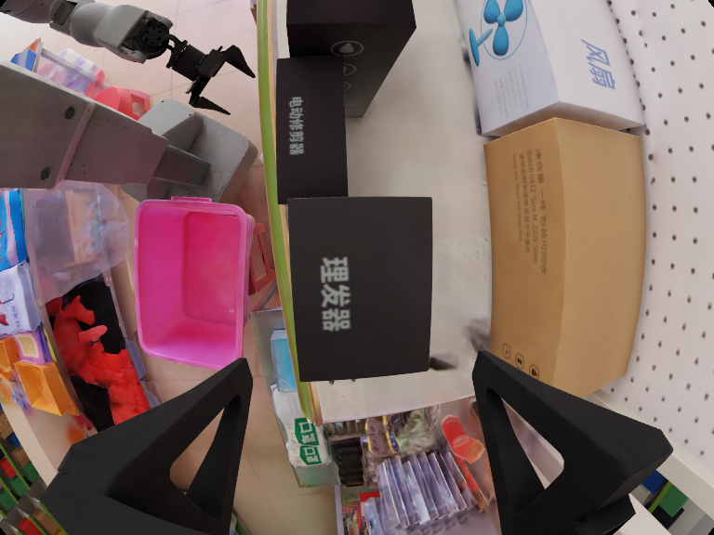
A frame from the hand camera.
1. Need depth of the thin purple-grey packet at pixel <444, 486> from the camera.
about 13.9 inches
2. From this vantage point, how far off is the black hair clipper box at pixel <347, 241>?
about 4.9 inches
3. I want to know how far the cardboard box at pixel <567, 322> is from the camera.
about 8.2 inches
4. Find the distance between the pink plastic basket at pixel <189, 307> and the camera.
about 45.5 inches
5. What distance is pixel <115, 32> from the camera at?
about 11.9 inches
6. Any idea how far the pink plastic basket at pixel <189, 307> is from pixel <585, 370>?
about 52.1 inches
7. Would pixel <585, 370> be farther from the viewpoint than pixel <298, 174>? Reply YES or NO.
YES
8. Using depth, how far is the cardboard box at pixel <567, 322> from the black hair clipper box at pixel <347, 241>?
about 8.1 inches
